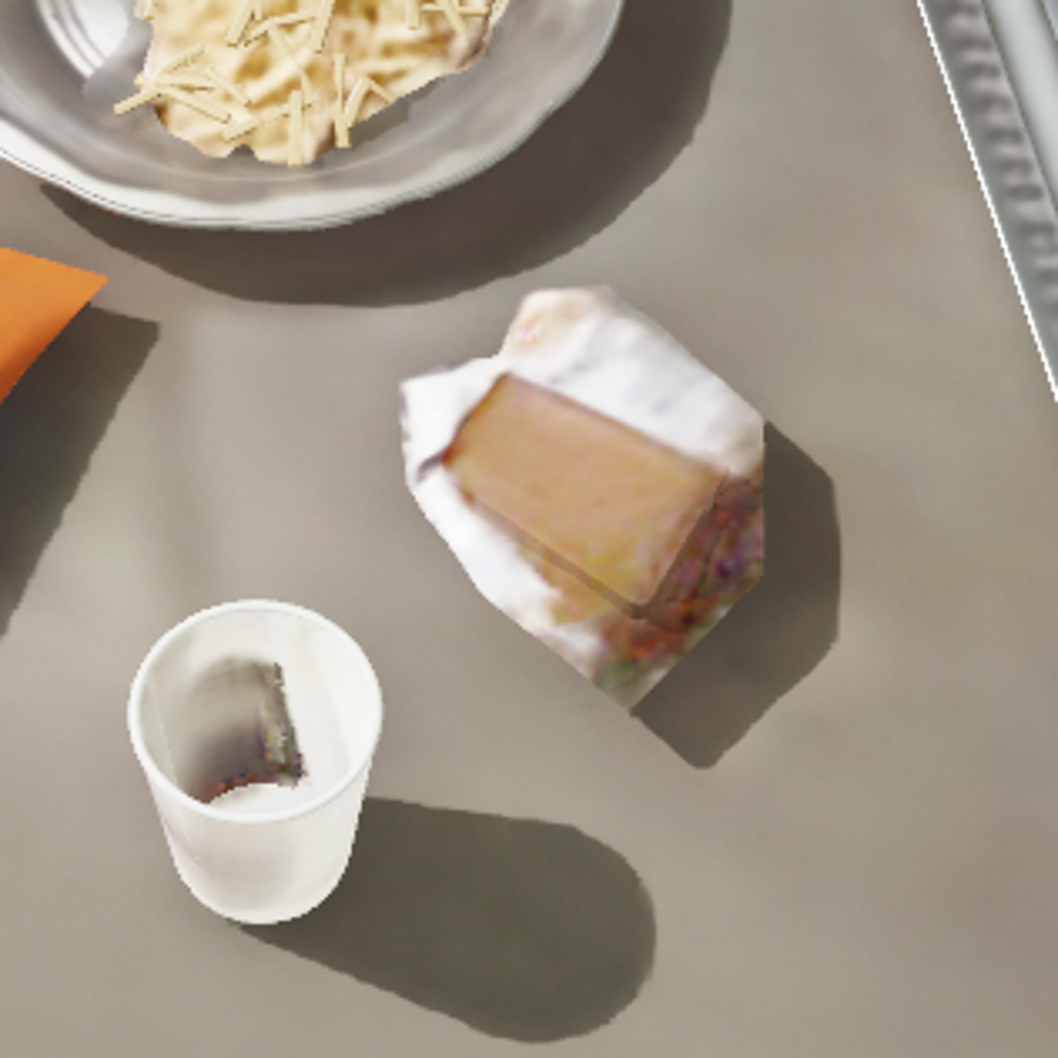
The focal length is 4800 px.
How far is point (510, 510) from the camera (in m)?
1.05
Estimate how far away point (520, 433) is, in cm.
106.1
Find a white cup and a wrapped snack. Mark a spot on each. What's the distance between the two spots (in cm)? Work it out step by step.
White cup: pixel (279, 684), depth ≈ 102.1 cm
Wrapped snack: pixel (580, 534), depth ≈ 104.9 cm
Gap in the image plane ≈ 7.3 cm
Depth gap = 104.9 - 102.1 = 2.8 cm
Straight-line distance = √(gap in the image plane² + depth gap²) = √(7.3² + 2.8²) = 7.8 cm
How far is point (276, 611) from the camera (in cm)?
99.7
